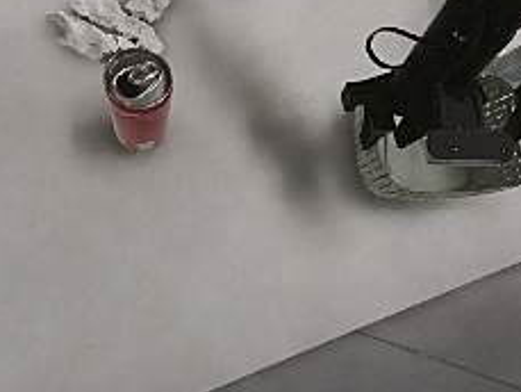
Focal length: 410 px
The span of the red soda can at x=133, y=80 from edge to edge is 5.1 cm.
Straight-line distance, the white waste paper at x=76, y=37 to the red soda can at x=133, y=80: 17.4 cm.
Measured from the camera, the red soda can at x=133, y=80 is 34.5 cm away.
